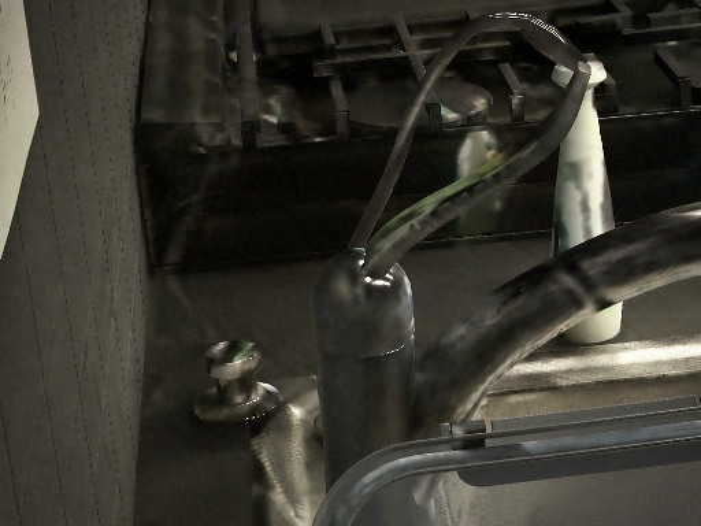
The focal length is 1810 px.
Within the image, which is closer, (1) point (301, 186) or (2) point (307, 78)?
(1) point (301, 186)

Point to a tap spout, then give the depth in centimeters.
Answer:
[655, 263], 72.7 centimeters

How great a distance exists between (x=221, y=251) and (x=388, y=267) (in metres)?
0.517

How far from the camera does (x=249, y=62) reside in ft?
4.440

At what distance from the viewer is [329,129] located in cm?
134.0

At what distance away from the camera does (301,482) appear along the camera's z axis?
0.956 meters

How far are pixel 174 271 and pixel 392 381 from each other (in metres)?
0.514

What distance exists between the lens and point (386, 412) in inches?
29.61

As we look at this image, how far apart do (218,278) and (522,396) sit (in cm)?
27.6

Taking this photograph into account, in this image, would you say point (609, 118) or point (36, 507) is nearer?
point (36, 507)

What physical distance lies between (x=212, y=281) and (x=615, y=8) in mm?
415

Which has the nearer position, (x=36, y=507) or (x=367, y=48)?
(x=36, y=507)

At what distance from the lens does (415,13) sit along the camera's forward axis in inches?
57.86

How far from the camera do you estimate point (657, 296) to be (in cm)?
114.6

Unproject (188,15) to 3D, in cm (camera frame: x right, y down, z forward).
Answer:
(-13.5, -20.5, 150.4)

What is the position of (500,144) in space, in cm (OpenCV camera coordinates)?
(10.1, -8.0, 122.3)

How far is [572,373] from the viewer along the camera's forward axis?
1.052m

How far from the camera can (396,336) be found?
74.3 cm
